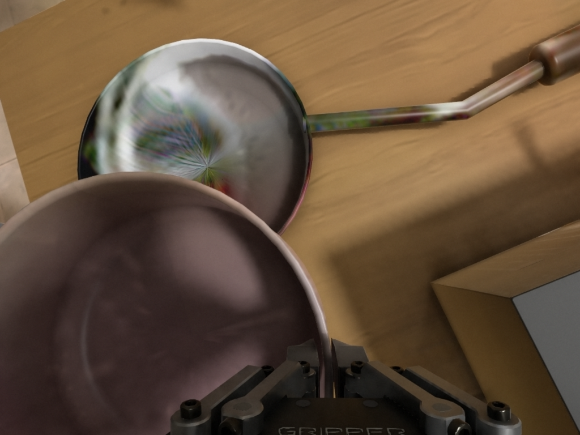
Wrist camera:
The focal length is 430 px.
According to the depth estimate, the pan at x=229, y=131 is 38 cm from the camera.
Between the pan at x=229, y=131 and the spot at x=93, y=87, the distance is 15 cm.
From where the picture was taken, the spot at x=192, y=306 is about 28 cm away.
